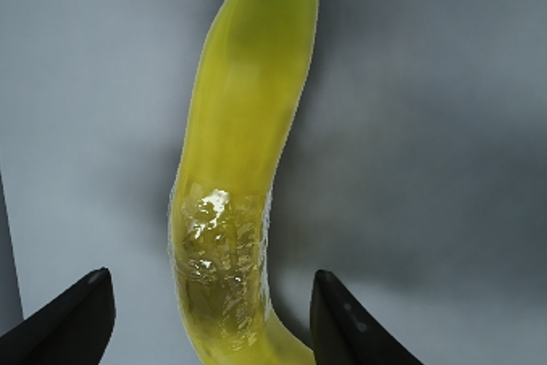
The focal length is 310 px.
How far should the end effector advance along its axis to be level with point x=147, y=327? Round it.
5 cm
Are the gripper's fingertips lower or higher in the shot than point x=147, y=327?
Higher
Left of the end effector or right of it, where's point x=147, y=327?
Left
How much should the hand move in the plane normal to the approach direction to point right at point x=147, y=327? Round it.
Left: 4 cm, down: 7 cm
